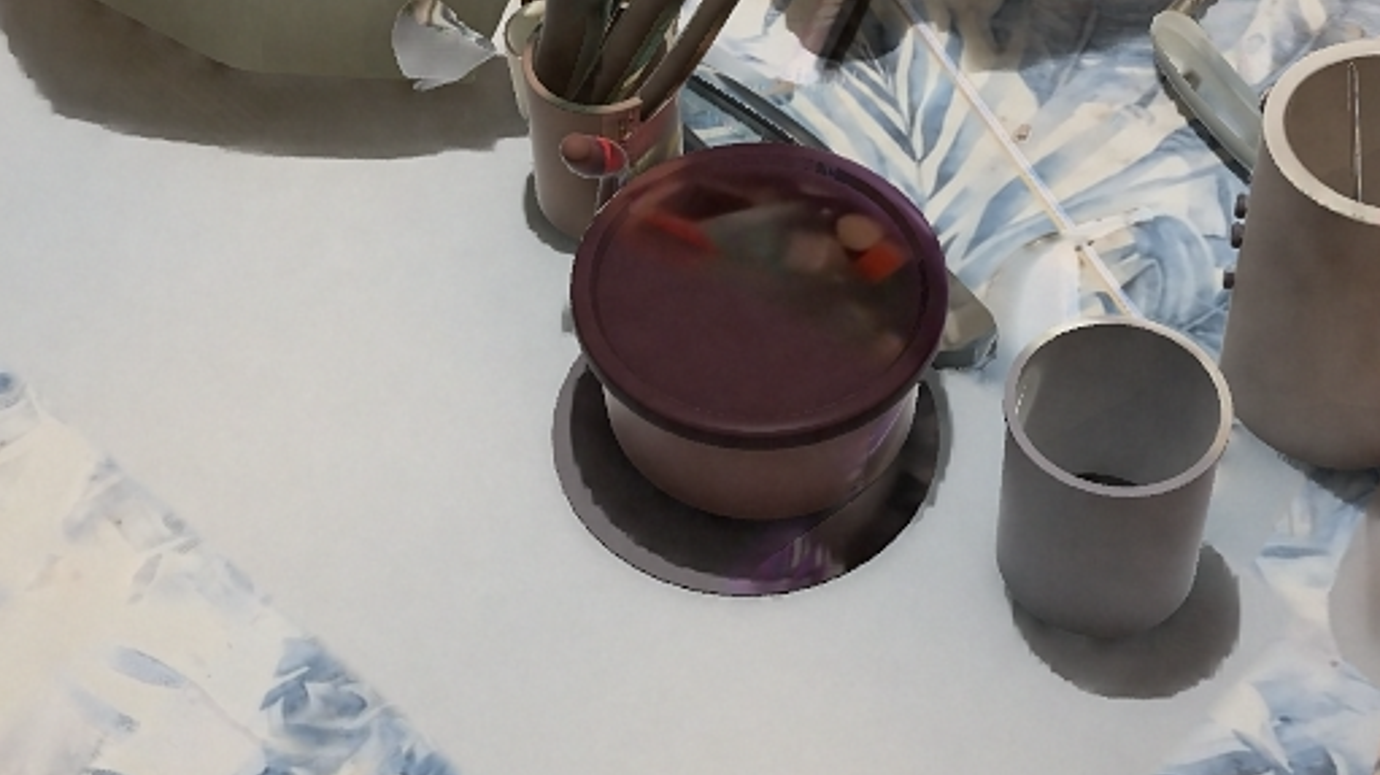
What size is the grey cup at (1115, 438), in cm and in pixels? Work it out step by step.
Actual size ≈ 12.6 cm
Edges: (1106, 636), (1121, 316)
Size in pixels = √((1121 - 1106)² + (636 - 316)²) = 320 px
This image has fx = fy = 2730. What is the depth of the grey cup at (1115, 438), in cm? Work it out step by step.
Distance from the camera = focal length × actual size / size in pixels = 2730 × 12.6 / 320 = 107.5 cm
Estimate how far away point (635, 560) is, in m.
1.101
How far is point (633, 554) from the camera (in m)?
1.103
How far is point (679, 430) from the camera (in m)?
1.050
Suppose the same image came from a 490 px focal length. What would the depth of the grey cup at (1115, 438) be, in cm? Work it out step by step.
Distance from the camera = focal length × actual size / size in pixels = 490 × 12.6 / 320 = 19.3 cm
